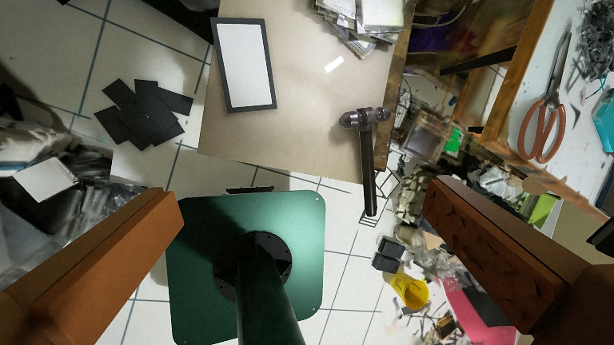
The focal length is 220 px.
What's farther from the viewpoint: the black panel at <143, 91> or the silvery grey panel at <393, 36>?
black panel
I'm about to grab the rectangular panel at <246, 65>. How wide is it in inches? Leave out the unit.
2.6
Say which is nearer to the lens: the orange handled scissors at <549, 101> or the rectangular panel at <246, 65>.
rectangular panel
